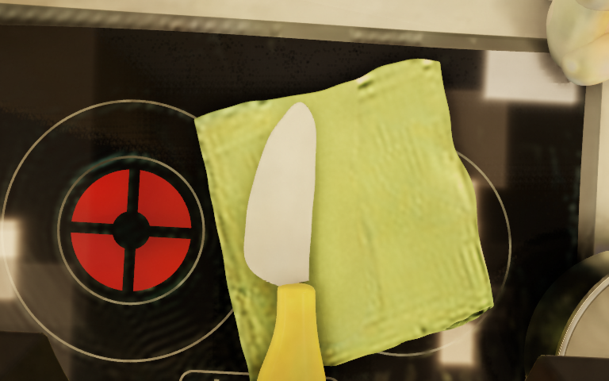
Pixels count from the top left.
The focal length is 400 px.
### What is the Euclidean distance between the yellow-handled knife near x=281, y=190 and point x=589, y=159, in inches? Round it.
approximately 5 inches

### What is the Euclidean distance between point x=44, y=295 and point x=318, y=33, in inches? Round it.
approximately 6 inches

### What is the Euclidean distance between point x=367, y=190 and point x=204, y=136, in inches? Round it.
approximately 3 inches

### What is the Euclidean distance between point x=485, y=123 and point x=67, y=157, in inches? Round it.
approximately 7 inches

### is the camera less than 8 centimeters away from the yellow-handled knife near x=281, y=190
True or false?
false

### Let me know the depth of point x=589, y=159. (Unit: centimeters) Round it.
approximately 17 centimeters

